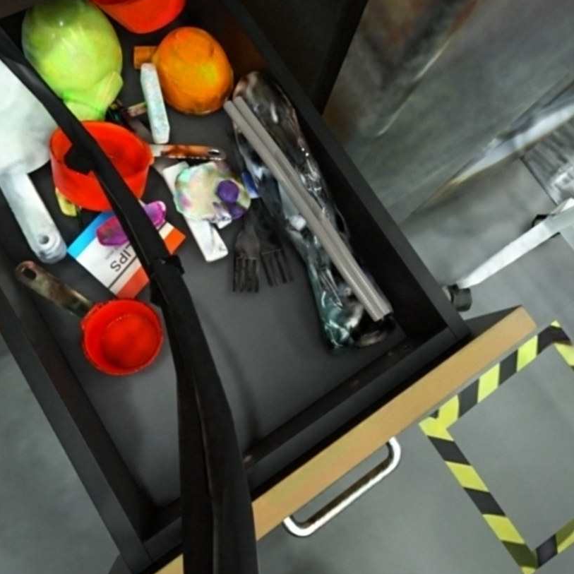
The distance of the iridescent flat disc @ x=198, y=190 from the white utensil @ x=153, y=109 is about 2.9 inches.
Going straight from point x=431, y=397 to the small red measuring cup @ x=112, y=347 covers 9.5 inches.
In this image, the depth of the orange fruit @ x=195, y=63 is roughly 14.8 inches.
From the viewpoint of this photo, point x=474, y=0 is 10.6 inches away.
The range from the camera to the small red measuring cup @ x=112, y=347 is 14.3 inches.
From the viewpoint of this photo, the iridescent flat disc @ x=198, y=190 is 15.0 inches away.
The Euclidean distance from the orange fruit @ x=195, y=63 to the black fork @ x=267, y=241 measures 6.3 inches.
